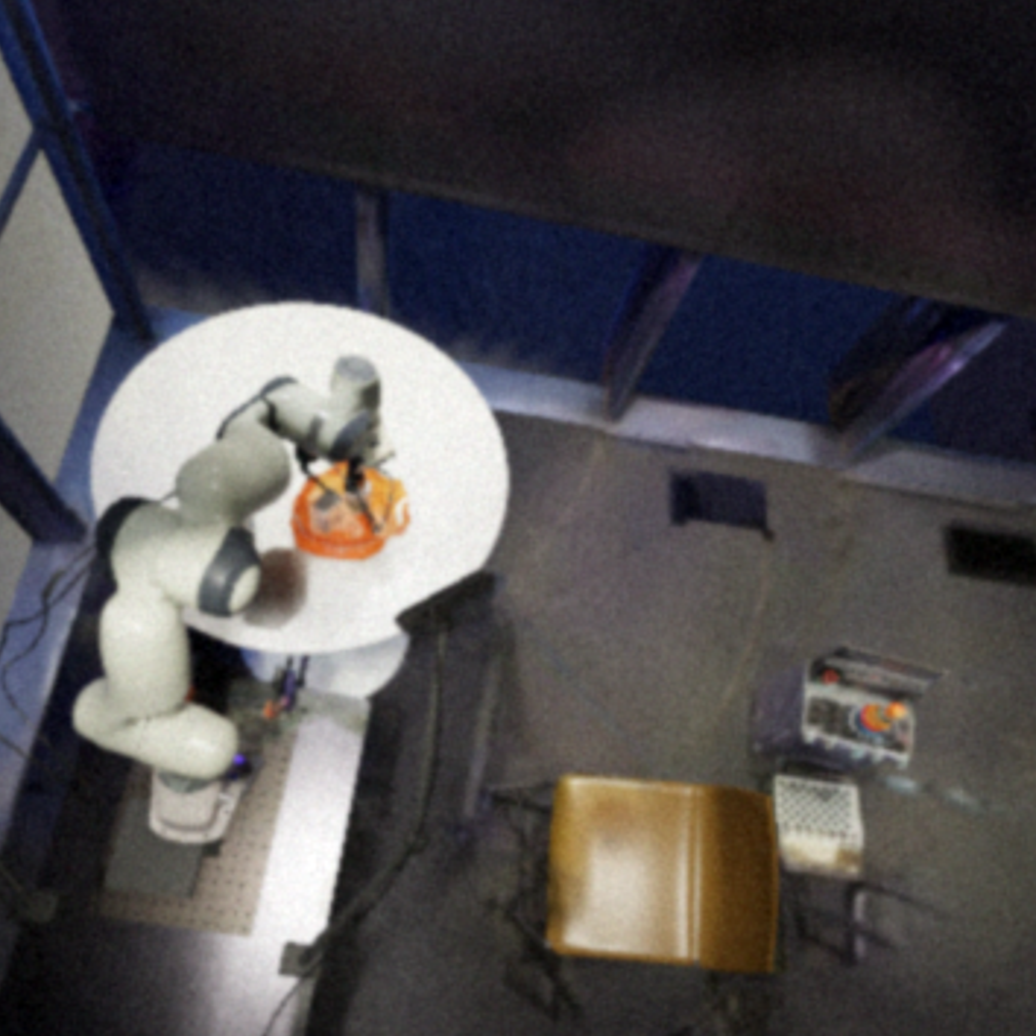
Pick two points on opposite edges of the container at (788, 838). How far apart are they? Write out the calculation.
Real size ≈ 31.2 cm
Edges: (779, 845), (863, 849)
Size in pixels = sqrt((863 - 779)^2 + (849 - 845)^2) = 84 px
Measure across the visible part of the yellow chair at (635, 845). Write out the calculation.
Real size ≈ 42.1 cm
Edges: (625, 959), (641, 779)
Size in pixels = sqrt((641 - 625)^2 + (959 - 779)^2) = 181 px
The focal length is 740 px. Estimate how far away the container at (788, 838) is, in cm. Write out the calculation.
Distance = focal length * real size / size in pixels = 740 * 31.2 / 84 = 274.9 cm
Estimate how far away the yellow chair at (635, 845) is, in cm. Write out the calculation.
Distance = focal length * real size / size in pixels = 740 * 42.1 / 181 = 172.1 cm
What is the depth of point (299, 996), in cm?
140.7
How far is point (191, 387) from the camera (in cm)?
168.3
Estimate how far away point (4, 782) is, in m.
2.293
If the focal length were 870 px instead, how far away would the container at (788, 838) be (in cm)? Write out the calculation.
Distance = focal length * real size / size in pixels = 870 * 31.2 / 84 = 323.1 cm
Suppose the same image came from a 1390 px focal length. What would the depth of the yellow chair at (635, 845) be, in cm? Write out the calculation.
Distance = focal length * real size / size in pixels = 1390 * 42.1 / 181 = 323.3 cm
